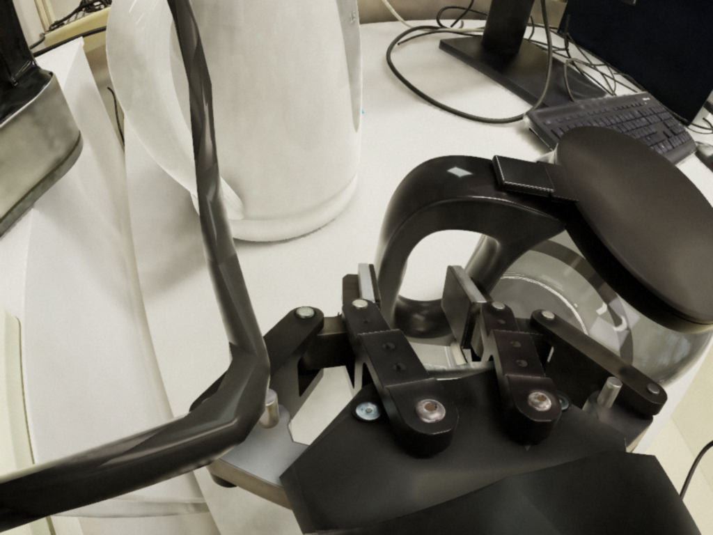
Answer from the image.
Say which is nearer to the lens: the black cable near (401, 79) or the spot at pixel (491, 37). Tell me briefly. The black cable near (401, 79) is nearer the lens.
Need to know how much deeper the spot at pixel (291, 81) is than the spot at pixel (319, 464). Tell me briefly. Something like 125 mm.
Which is further off, the spot at pixel (682, 211) or the spot at pixel (529, 406)? Tell me briefly. The spot at pixel (682, 211) is the farther one.
Give me the depth of the spot at pixel (134, 88). Tell me briefly. It's 129 mm away.
What distance separates the spot at pixel (475, 318) from the camera? Tell me briefly. 133 mm.
How far is it from the spot at pixel (319, 464) over to the black cable near (401, 79)? Tell me briefly. My estimate is 490 mm.
What is the Euclidean distance between the spot at pixel (529, 406) and the spot at pixel (475, 318)? Tell me briefly. They're about 65 mm apart.
